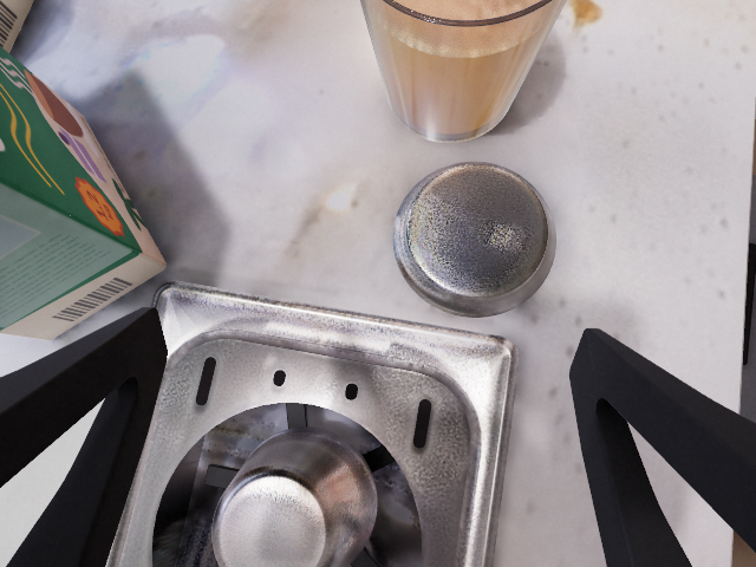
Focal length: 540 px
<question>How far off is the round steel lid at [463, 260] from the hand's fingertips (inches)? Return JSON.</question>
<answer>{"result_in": 4.5}</answer>
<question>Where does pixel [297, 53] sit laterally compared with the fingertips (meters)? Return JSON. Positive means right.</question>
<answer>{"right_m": -0.041}</answer>
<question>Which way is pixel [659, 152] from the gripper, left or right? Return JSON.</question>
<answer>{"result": "right"}</answer>
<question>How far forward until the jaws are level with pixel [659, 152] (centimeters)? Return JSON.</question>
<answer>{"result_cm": 14.3}</answer>
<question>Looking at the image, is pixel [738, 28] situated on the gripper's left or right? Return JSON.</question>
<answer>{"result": "right"}</answer>
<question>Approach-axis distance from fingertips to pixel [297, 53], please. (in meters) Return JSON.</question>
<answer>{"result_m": 0.190}</answer>
